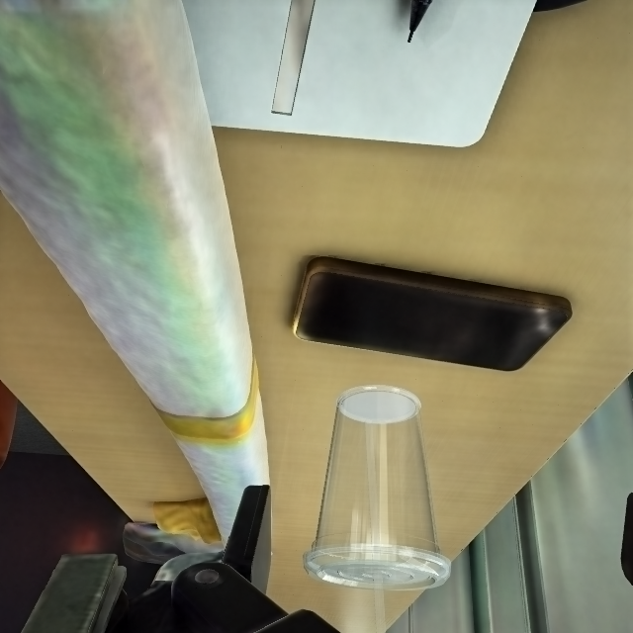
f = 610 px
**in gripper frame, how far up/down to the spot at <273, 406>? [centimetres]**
down by 7.5

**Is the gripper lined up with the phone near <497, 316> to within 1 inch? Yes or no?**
no

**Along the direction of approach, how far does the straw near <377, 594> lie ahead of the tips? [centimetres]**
19.6

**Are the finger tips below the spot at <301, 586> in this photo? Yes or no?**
no

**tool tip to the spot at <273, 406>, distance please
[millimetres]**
327

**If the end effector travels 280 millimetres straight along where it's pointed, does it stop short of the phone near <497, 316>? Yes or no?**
no

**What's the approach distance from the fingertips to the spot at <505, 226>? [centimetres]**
14.3

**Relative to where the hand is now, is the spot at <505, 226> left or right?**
right

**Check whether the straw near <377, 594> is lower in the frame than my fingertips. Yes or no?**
yes

